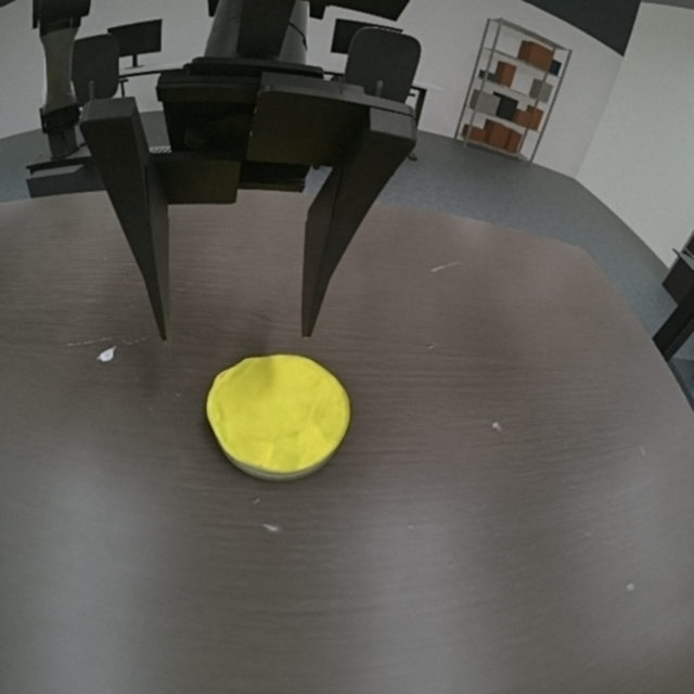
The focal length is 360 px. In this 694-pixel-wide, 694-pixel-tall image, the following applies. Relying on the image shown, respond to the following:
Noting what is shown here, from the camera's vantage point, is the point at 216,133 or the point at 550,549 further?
the point at 550,549

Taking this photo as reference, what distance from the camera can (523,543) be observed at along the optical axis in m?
0.201

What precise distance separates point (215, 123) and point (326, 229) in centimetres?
7.2

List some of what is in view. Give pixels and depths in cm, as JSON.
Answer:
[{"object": "round yellow container", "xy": [251, 403], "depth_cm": 22.6}]

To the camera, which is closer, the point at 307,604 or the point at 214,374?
the point at 307,604

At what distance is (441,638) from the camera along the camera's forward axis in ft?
0.514

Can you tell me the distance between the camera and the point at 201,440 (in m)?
0.221

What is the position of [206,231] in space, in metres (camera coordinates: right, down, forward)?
(-0.164, -0.135, 0.386)

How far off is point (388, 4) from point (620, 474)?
14.46 inches

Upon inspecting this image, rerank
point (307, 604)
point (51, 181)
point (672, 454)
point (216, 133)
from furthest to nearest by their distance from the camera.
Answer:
1. point (51, 181)
2. point (672, 454)
3. point (307, 604)
4. point (216, 133)

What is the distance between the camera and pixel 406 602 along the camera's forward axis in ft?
0.562

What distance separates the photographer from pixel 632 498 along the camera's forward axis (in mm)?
230

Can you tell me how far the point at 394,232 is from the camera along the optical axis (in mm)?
444

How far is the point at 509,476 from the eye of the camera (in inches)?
9.32

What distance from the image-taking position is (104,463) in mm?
194

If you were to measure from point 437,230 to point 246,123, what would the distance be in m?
0.381

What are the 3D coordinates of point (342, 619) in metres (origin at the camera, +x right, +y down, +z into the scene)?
(-0.003, 0.151, 0.160)

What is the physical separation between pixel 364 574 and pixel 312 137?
0.740ft
